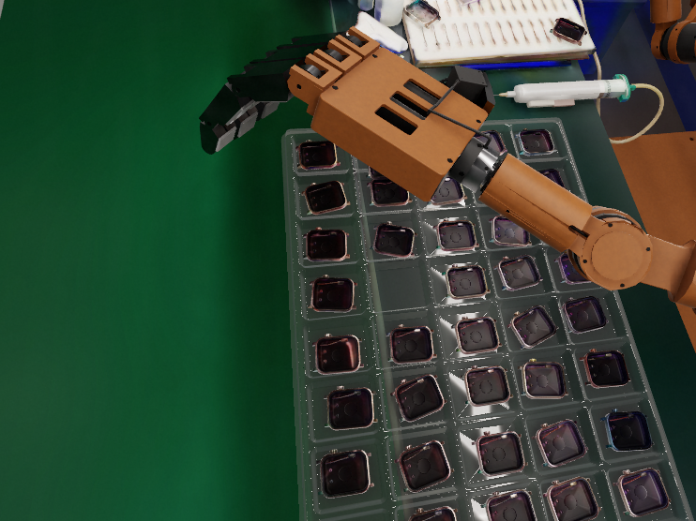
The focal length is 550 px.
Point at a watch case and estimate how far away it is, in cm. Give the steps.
Position in the image: (479, 394)
Opposite edges: (465, 388), (508, 380)
Size in the image = √((508 - 465)² + (388 - 380)²) = 44 px
True size ≈ 4.6 cm
Distance = focal length × true size / size in the image = 550 × 4.6 / 44 = 57.5 cm
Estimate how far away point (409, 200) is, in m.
0.657
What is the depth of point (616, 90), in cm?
77.3
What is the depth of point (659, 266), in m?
0.519
